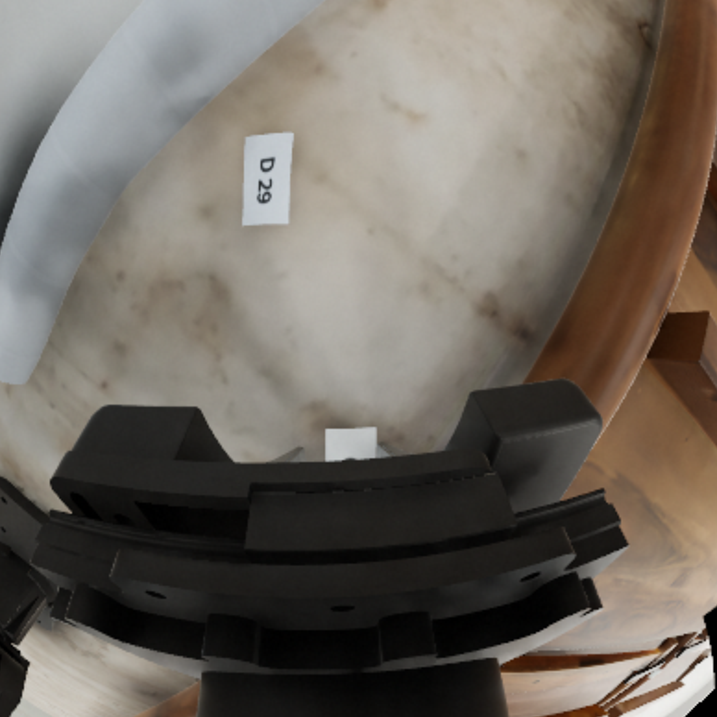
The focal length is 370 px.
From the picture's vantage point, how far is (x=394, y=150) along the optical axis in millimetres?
130

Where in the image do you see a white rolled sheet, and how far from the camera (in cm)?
(4, 58), 5.2 cm

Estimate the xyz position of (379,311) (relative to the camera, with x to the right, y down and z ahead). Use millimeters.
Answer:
(9, -19, 148)

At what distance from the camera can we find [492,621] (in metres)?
0.04

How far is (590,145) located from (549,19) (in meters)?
0.07

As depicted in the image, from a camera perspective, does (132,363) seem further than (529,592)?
Yes

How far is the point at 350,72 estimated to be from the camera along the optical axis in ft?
0.39

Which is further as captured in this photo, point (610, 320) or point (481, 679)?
point (610, 320)

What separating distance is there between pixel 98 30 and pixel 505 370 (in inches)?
9.20

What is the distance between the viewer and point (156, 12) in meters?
0.06

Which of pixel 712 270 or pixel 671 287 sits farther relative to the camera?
pixel 712 270

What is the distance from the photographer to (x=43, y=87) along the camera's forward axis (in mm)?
77

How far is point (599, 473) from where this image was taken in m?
0.14

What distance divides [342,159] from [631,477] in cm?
20.1

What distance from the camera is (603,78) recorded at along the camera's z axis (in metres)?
0.12

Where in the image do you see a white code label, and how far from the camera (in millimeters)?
[270, 170], 125 millimeters

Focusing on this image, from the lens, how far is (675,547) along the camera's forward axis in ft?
0.57

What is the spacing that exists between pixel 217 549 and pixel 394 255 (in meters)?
0.13

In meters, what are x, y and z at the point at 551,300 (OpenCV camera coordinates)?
(0.089, -0.024, 0.153)
